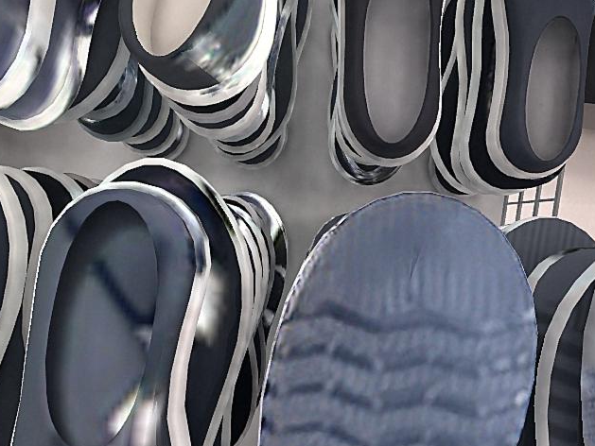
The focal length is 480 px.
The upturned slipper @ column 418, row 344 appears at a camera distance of eight inches.
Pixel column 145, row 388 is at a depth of eight inches.
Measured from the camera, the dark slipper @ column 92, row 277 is nine inches away.
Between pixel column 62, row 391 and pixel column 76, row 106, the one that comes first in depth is pixel column 62, row 391.
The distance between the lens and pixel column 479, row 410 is eight inches.
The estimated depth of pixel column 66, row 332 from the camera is nine inches.
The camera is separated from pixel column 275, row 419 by eight inches.
